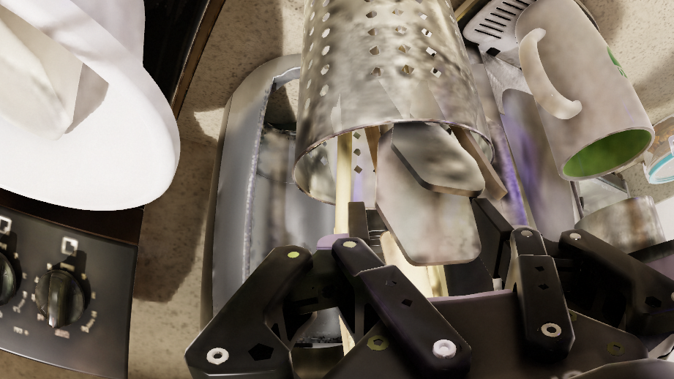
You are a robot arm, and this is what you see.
To line up with the white mug at (555, 74), the gripper must shift right.
The straight-line distance between the gripper tips and the stove knob at (60, 287) is 11.6 in.
Measured from the fingertips, the coffeemaker drip tray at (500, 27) is 9.3 in away.
To grasp the point at (495, 104), the jaws have to slide right.
